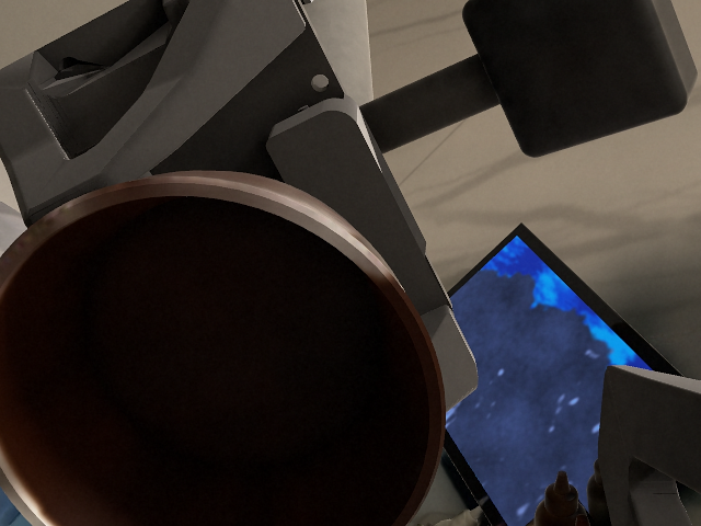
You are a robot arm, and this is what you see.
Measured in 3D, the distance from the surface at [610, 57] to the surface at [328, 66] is 6 centimetres.
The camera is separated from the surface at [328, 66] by 22 centimetres.
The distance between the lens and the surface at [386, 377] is 15 centimetres.
